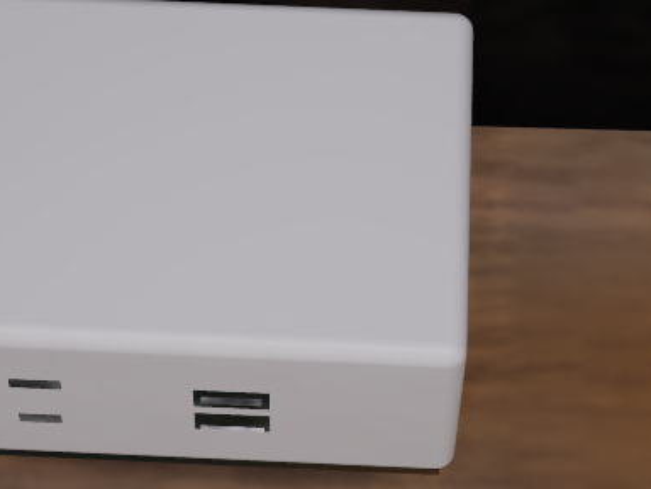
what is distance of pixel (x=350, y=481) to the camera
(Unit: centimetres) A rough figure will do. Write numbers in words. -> Forty-nine centimetres.
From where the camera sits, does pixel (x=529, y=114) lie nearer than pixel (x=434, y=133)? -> No.
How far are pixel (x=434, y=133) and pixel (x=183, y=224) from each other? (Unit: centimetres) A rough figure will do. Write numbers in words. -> Five centimetres.
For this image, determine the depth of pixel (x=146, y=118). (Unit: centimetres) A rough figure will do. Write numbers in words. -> Forty-eight centimetres.
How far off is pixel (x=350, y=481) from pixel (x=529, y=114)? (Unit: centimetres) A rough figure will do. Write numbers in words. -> Eleven centimetres.
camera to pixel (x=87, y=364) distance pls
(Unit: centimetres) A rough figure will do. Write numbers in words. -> Forty-six centimetres.
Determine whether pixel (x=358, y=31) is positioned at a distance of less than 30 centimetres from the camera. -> No.
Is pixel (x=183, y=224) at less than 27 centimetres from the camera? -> No.
